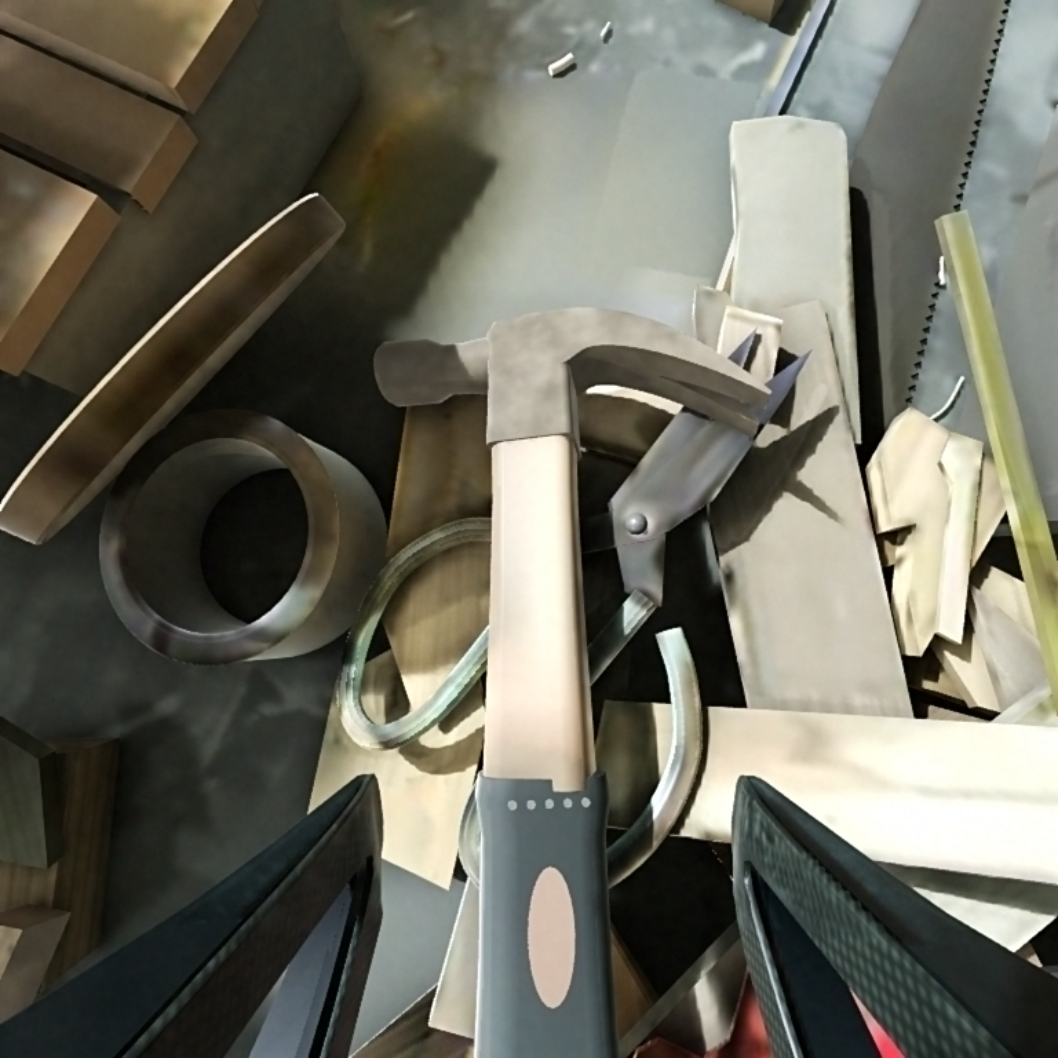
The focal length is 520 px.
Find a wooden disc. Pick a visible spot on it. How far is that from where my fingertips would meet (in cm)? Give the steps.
Where the fingertips would meet: at (551, 809), depth ≈ 8.8 cm
Wooden disc: at (157, 390), depth ≈ 12.8 cm
Ahead = object depth − fingertip depth = 12.8 − 8.8 = 4.0 cm
Right of the fingertips ≈ -9.6 cm
Down from the fingertips ≈ -8.2 cm
Straight-line distance = √(ahead² + right² + down²) = √(4.0² + (-9.6)² + (-8.2)²) = 13.2 cm
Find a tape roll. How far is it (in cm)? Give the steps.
Position in the image: (141, 498)
Opposite edges: (175, 659), (299, 434)
Size in pixels = √((299 − 175)² + (659 − 434)²) = 257 px
Actual size ≈ 9.8 cm
Distance = focal length × actual size / size in pixels = 520 × 9.8 / 257 = 19.8 cm
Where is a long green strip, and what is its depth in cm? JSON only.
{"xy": [999, 404], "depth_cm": 19.8}
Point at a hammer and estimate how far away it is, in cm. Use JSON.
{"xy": [518, 801], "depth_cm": 13.9}
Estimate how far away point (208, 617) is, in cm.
22.7
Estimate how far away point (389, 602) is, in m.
0.21
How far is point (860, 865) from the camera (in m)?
0.06
